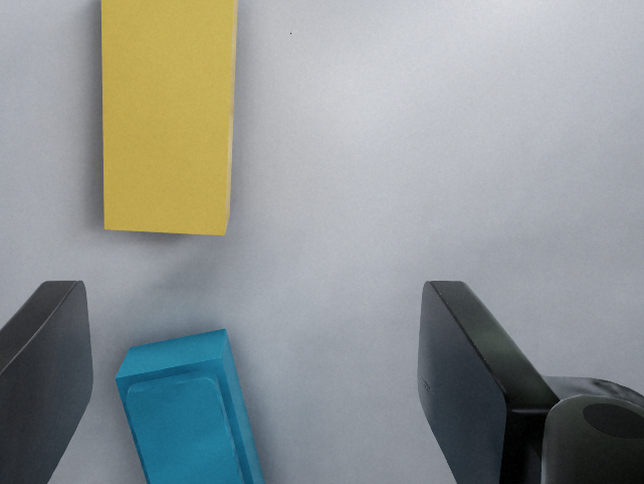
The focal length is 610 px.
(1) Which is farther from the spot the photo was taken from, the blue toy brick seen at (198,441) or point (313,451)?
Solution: Point (313,451).
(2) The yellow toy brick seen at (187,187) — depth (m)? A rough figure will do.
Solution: Roughly 0.16 m.
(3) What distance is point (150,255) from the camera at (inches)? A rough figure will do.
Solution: Roughly 7 in.
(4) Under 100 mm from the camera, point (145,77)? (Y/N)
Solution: N.
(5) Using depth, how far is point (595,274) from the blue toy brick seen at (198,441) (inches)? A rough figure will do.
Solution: Roughly 5 in.
